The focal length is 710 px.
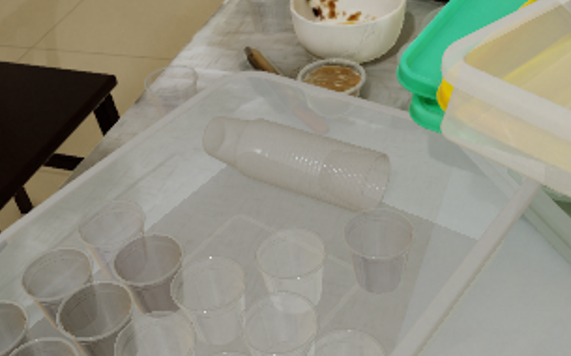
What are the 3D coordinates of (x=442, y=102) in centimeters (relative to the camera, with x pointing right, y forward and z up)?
(9.4, 42.8, 4.4)

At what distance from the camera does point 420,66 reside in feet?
1.569

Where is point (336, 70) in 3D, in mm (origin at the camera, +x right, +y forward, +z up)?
(43, 612, 90)

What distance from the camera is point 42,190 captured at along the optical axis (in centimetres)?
188.2

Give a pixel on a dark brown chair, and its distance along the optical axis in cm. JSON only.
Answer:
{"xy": [21, 118], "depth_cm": 132.7}

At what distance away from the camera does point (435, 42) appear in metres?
0.497

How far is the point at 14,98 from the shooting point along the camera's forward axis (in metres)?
1.386

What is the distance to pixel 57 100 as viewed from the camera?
1365mm

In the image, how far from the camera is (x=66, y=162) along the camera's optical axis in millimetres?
1609

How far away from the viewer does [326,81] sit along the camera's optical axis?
59.8 cm

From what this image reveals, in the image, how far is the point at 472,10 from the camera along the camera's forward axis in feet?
1.714

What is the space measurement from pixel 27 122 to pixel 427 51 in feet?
3.282
